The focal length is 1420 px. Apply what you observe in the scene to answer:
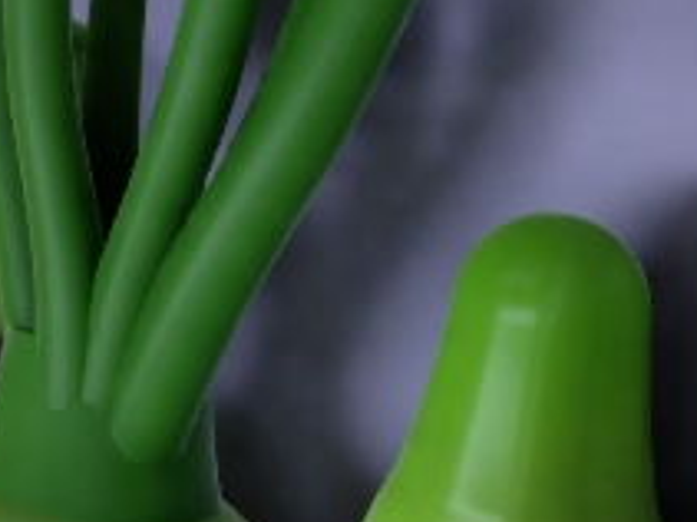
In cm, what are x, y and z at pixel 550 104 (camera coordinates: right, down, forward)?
(1.7, -1.3, 12.1)

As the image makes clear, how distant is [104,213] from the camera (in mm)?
122

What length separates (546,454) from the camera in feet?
0.298

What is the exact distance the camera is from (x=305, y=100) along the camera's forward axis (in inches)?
3.88

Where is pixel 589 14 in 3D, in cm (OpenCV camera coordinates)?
(2.0, -2.0, 11.7)

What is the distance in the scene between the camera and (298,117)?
9.9cm

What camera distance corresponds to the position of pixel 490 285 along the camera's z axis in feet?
0.302

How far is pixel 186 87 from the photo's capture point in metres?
0.100

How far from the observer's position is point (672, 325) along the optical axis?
0.112m

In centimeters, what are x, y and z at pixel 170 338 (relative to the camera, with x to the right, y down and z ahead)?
(-1.3, 0.6, 10.5)

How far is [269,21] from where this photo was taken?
5.46 inches

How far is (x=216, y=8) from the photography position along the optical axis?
9.9cm

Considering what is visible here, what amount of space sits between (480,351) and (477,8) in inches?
1.64
